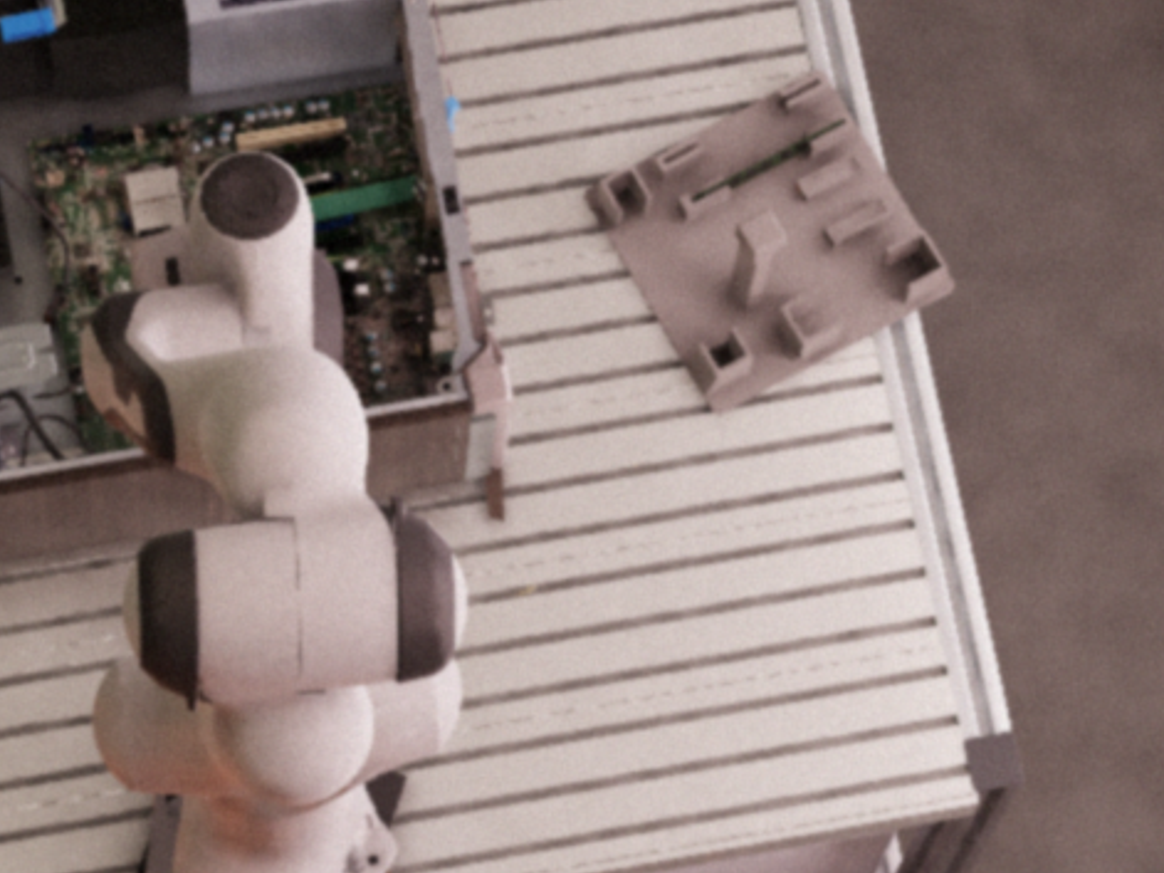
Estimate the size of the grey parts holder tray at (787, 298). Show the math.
Real size ≈ 22.1 cm
Edges: (647, 305), (888, 175)
Apparent size = √((888 - 647)² + (305 - 175)²) = 274 px
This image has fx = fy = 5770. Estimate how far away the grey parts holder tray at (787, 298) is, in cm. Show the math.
Distance from the camera = focal length · real size / apparent size = 5770 · 22.1 / 274 = 465.4 cm
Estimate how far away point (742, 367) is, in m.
4.476
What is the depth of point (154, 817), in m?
4.346
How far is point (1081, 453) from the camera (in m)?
5.371
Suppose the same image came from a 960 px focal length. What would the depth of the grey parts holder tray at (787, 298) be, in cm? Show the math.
Distance from the camera = focal length · real size / apparent size = 960 · 22.1 / 274 = 77.4 cm
